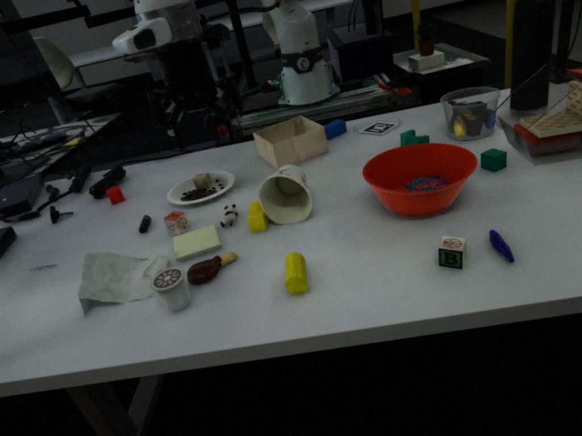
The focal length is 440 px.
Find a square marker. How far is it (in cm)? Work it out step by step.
Pixel: (383, 125)
Opposite edges: (353, 130), (402, 123)
Size in pixels = √((402 − 353)² + (130 − 123)²) = 49 px
True size ≈ 11.8 cm
Depth = focal length × true size ÷ size in pixels = 440 × 11.8 ÷ 49 = 106.0 cm
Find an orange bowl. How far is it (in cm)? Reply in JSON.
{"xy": [437, 157], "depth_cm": 75.0}
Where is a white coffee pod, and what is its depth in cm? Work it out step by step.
Pixel: (168, 279)
Opposite edges: (161, 271), (188, 305)
Size in pixels = √((188 − 161)² + (305 − 271)²) = 43 px
True size ≈ 6.2 cm
Depth = focal length × true size ÷ size in pixels = 440 × 6.2 ÷ 43 = 63.4 cm
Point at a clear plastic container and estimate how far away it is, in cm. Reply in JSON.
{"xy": [519, 116], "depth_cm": 74.7}
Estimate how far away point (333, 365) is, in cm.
137.5
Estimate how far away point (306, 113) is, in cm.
125.0
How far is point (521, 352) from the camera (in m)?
1.271
